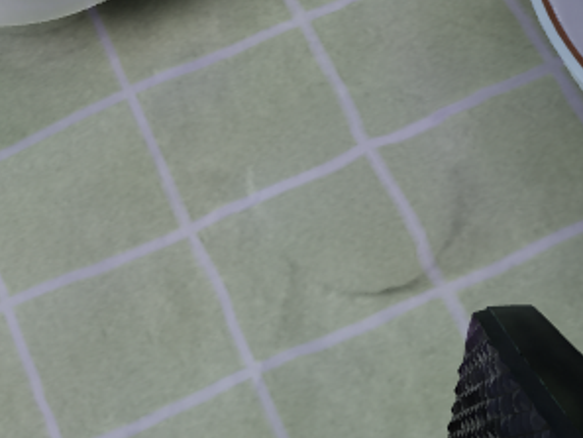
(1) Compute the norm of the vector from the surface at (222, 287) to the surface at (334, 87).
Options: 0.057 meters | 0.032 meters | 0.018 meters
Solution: 0.057 meters
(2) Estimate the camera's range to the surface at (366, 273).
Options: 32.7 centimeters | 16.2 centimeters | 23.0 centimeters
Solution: 32.7 centimeters
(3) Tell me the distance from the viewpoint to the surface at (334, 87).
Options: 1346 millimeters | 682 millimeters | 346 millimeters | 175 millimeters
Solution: 346 millimeters
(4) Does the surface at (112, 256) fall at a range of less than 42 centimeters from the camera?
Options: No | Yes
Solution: Yes
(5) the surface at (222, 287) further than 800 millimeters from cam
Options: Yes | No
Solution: No
